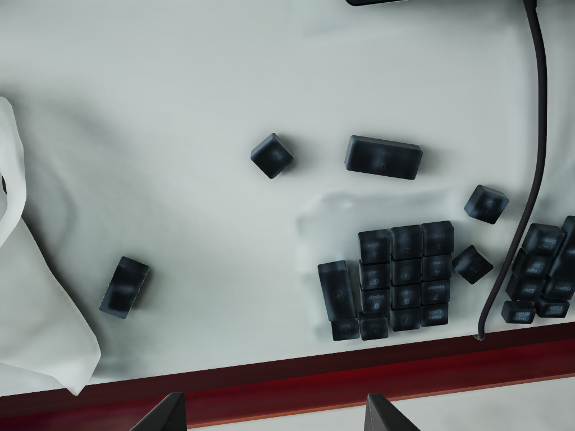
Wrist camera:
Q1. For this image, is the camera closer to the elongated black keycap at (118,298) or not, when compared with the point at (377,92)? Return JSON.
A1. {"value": false}

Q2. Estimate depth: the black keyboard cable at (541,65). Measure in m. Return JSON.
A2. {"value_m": 0.219}

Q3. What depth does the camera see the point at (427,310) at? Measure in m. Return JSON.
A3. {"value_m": 0.285}

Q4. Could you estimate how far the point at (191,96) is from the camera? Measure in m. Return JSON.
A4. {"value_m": 0.236}

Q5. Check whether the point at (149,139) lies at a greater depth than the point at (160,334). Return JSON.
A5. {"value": false}

